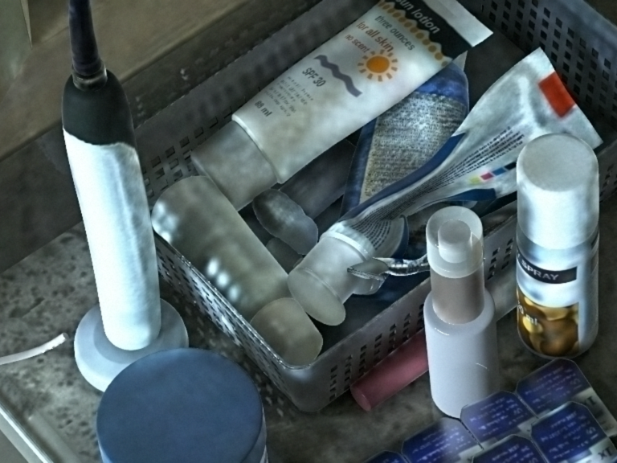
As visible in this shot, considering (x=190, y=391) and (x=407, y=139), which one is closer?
(x=190, y=391)

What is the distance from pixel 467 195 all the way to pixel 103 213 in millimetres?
184

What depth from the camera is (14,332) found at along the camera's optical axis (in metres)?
1.378

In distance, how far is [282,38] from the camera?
1394 millimetres

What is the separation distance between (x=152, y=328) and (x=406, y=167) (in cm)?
14.1

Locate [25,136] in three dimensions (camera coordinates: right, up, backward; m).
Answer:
(-0.124, 0.042, -1.336)

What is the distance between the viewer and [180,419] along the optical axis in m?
1.280

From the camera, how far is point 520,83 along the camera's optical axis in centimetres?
138.0

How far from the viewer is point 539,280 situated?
4.269 feet

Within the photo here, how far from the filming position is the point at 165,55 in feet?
4.476

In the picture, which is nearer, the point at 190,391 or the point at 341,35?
the point at 190,391

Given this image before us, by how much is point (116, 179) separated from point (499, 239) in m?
0.181

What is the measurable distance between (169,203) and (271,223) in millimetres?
48

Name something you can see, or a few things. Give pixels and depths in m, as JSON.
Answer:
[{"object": "electric toothbrush", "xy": [130, 233], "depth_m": 1.280}, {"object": "small white bottle", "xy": [472, 352], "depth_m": 1.290}]

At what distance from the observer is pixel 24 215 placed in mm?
1378

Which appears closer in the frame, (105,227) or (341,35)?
(105,227)

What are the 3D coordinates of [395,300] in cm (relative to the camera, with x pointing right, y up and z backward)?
(3.9, -3.1, -135.9)

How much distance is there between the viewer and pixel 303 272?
1326 mm
